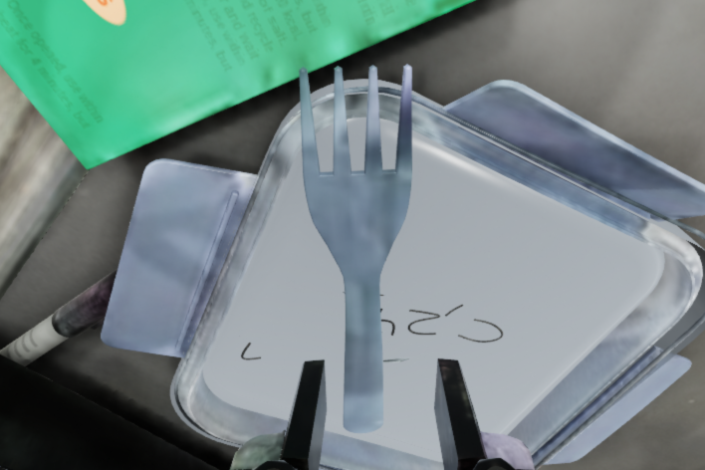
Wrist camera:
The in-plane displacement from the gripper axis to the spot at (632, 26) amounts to 71 millimetres right and 108 millimetres up.
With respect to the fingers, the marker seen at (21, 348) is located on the left.
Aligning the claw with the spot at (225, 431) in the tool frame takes 65 millimetres left and 51 millimetres down.
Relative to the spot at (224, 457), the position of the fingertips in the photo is higher.
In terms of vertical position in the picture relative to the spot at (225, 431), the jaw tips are further up.
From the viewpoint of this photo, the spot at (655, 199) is 131 millimetres away.
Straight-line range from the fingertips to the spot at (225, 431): 87 millimetres.
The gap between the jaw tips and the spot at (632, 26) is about 131 millimetres.
